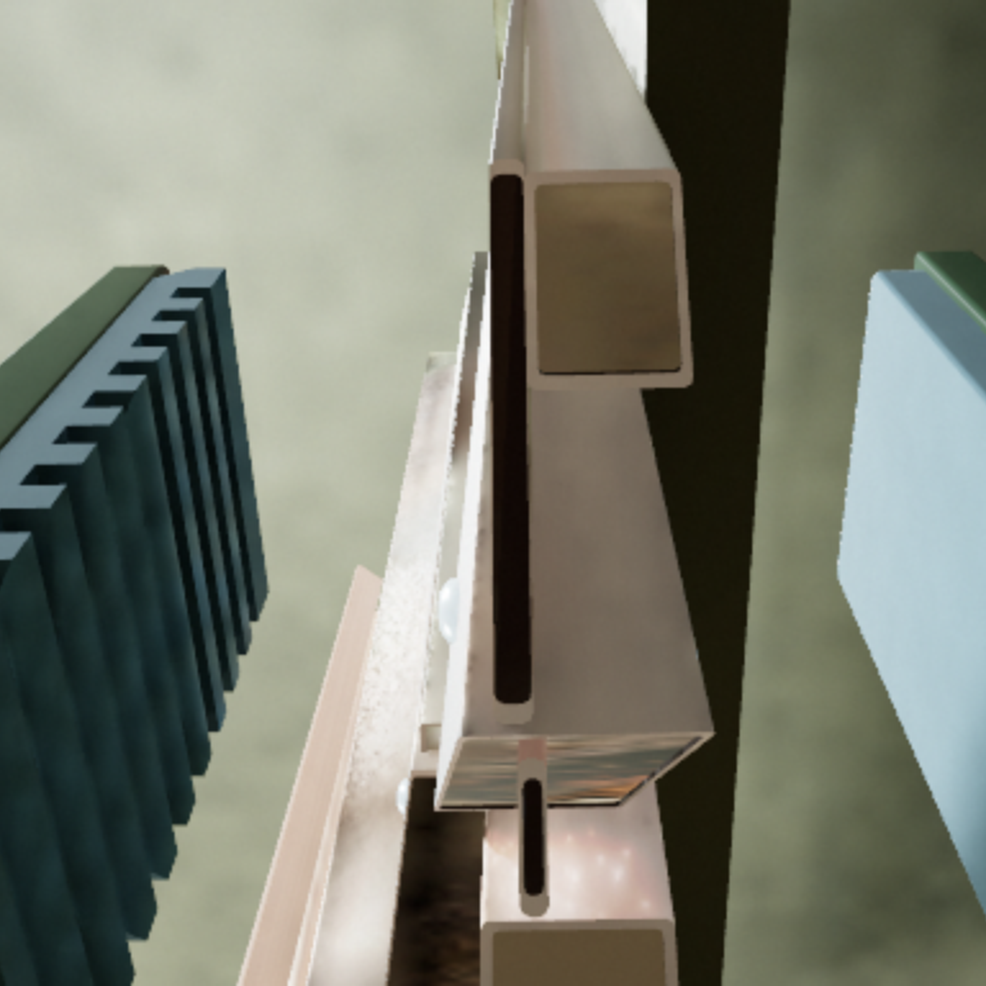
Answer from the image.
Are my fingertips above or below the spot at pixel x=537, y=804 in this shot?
above

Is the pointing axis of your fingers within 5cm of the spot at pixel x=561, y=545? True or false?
true

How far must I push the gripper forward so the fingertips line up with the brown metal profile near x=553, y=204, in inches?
1.7in

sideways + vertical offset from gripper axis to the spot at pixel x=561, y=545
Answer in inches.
0.1in to the right, 1.2in down

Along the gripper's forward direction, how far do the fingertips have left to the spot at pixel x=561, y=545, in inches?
1.4in

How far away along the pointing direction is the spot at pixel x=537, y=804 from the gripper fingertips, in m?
0.007m

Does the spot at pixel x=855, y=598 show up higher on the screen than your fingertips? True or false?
false

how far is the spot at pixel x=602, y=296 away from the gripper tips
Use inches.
1.4in

